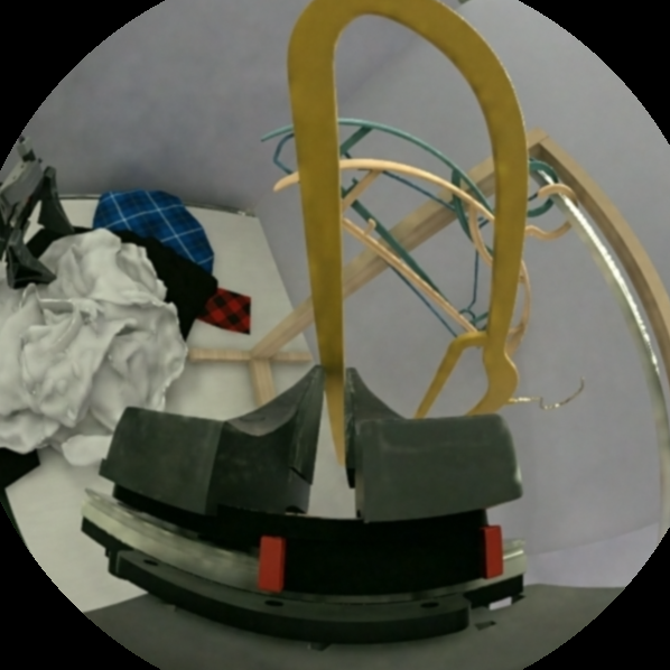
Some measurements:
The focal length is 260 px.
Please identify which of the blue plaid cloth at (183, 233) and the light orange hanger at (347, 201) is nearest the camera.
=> light orange hanger
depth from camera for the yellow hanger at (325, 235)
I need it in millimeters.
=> 81
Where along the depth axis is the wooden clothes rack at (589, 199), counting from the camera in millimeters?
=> 133
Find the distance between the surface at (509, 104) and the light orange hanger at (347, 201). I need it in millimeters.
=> 174
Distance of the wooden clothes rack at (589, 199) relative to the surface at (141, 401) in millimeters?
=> 596
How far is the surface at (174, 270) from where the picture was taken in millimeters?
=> 426
